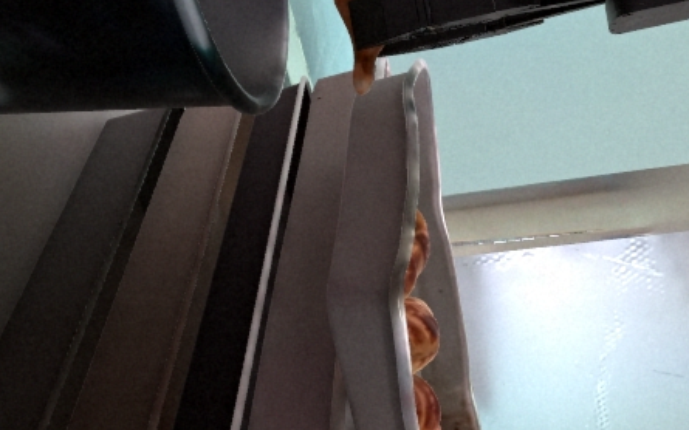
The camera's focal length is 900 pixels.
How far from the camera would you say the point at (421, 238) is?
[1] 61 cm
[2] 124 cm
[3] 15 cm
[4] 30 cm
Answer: [1]
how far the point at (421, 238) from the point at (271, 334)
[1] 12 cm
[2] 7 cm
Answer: [1]
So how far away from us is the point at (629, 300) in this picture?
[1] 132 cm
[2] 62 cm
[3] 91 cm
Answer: [1]
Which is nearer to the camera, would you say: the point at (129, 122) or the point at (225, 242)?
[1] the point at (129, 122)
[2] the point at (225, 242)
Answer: [2]
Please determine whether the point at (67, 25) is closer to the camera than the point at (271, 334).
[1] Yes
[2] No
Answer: [1]
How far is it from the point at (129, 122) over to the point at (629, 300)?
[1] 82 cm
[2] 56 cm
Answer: [1]
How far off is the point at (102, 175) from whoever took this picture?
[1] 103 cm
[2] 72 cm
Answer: [2]
